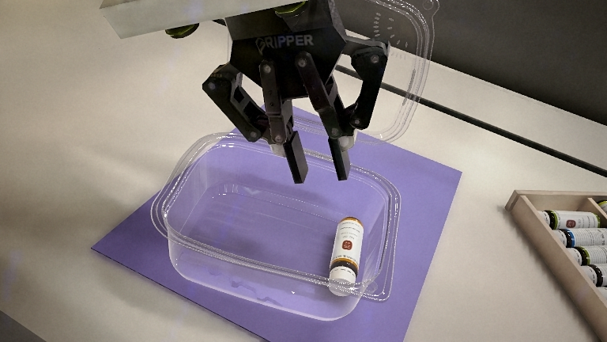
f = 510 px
[request] Which of the spot at (20, 68) or the small white bottle seen at (343, 256) is the shorter distance from the camera?
A: the small white bottle seen at (343, 256) B: the spot at (20, 68)
[reply] A
[request] For this image, determine the depth of the spot at (133, 252).
A: 147 centimetres B: 42 centimetres C: 97 centimetres D: 64 centimetres
[reply] B
[request] From where this photo was taken, how far away is the spot at (495, 77)?
A: 19 centimetres B: 86 centimetres C: 40 centimetres
[reply] B
[request] Quick sanity check: the spot at (157, 298) more than 70 centimetres out from the camera?
A: No B: Yes
[reply] A
[request] The spot at (507, 169): more than 30 centimetres from the lens or not?
A: No B: Yes
[reply] B
[request] Where along the depth axis is the spot at (186, 5), counting from the camera?
A: 25 centimetres B: 5 centimetres C: 12 centimetres D: 3 centimetres
[reply] A
[request] Report the depth value at the spot at (412, 147).
A: 288 centimetres B: 30 centimetres C: 64 centimetres D: 136 centimetres
[reply] C
